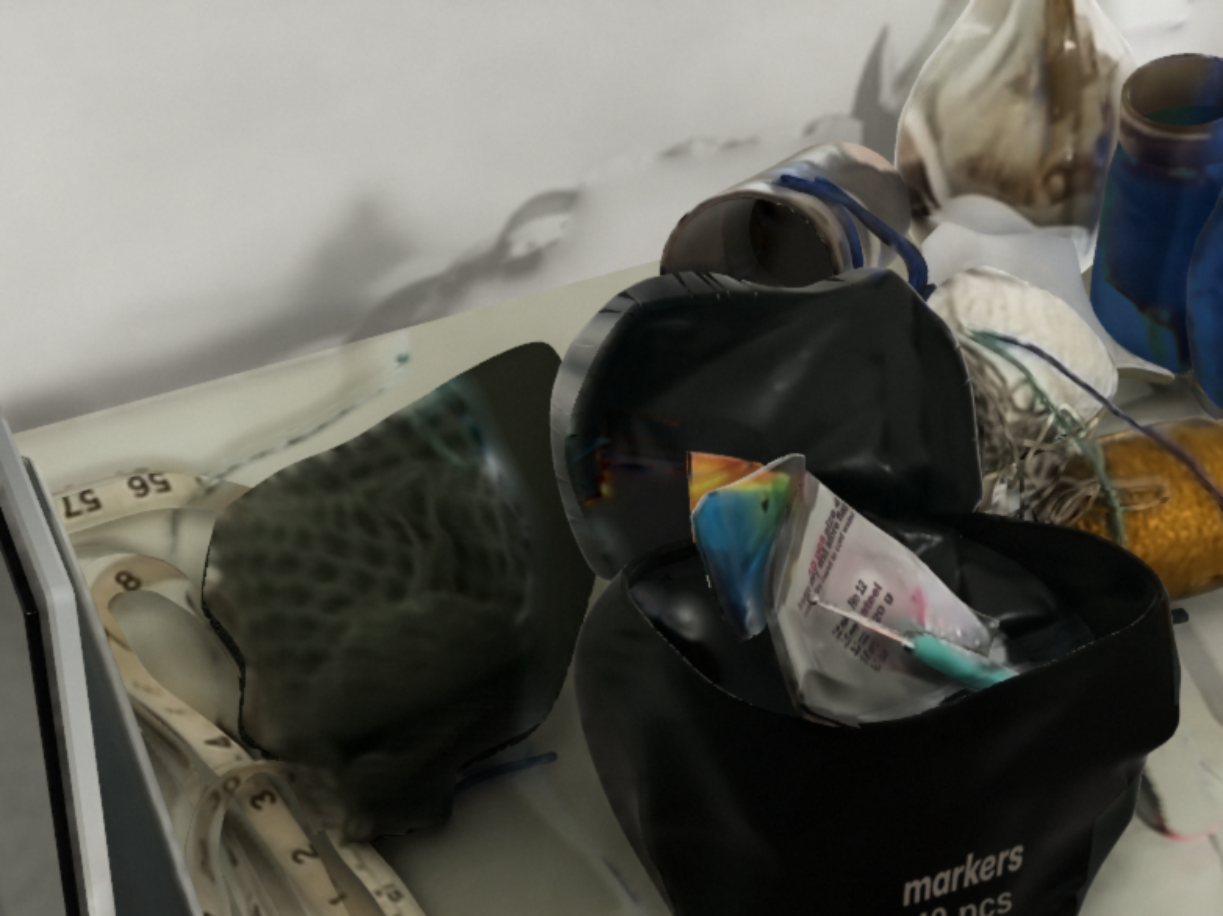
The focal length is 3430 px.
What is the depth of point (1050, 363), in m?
1.088
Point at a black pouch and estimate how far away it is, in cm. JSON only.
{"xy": [864, 899], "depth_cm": 95.7}
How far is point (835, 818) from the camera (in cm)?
93.3
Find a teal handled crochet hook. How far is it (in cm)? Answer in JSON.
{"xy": [943, 661], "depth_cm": 95.5}
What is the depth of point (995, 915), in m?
0.977
